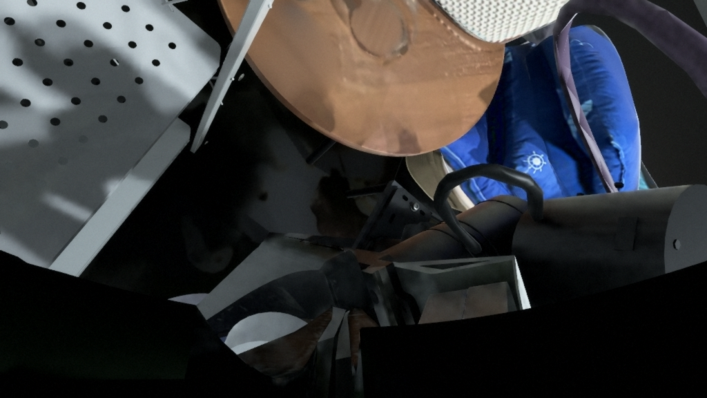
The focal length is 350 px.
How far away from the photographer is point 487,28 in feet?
1.820

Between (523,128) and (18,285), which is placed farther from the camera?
(523,128)

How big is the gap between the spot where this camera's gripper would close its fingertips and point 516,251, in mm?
93

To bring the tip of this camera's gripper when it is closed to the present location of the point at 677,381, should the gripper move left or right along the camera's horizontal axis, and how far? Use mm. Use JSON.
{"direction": "right", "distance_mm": 22}

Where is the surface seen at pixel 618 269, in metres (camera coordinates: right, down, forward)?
(0.091, 0.024, 0.121)

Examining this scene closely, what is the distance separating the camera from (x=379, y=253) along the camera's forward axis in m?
0.148

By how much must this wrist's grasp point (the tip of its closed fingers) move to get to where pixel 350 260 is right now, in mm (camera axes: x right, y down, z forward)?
(2, -12, 9)

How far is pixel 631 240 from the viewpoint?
0.118 m

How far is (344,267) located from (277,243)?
2.93 inches

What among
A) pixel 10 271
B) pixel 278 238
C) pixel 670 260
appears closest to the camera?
pixel 10 271

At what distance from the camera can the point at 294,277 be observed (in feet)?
0.417

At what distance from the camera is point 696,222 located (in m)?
0.120

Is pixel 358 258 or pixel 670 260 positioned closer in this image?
pixel 670 260

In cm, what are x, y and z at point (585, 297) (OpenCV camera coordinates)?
(1.0, 0.4, 1.5)

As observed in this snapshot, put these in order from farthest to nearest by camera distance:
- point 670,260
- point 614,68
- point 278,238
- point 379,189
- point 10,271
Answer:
1. point 379,189
2. point 614,68
3. point 278,238
4. point 670,260
5. point 10,271

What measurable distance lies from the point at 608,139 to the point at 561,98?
10.8 cm

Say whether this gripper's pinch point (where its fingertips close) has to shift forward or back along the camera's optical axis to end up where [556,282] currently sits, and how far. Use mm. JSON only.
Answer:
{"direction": "forward", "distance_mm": 36}

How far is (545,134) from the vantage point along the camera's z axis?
61.7cm

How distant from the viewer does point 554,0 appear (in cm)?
47.0

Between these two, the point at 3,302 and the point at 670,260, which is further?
the point at 670,260

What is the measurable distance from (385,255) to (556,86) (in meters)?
0.616

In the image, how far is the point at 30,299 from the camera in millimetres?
15

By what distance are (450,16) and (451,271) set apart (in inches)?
22.40

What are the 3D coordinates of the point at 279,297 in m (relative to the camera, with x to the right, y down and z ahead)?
(-0.028, 0.038, 0.136)

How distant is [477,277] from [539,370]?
0.078m

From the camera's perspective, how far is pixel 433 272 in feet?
0.367

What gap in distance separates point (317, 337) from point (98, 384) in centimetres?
3.7
